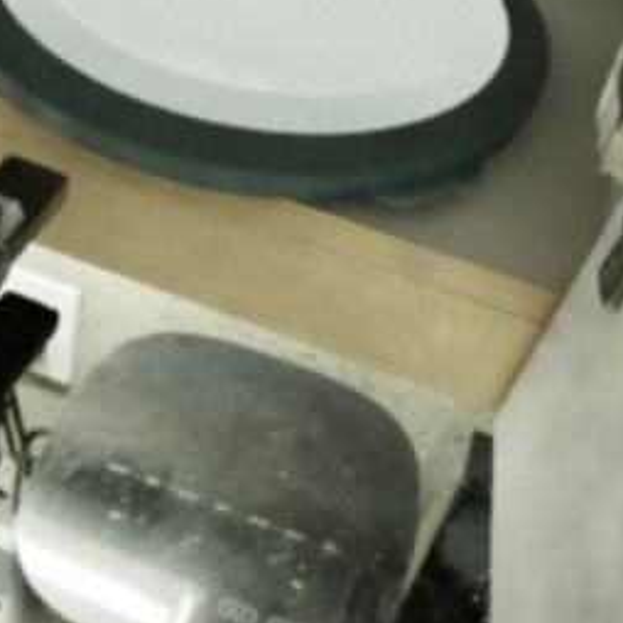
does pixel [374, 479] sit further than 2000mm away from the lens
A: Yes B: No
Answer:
B
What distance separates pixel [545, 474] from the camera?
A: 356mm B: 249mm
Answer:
A
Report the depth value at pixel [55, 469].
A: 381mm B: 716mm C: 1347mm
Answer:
B
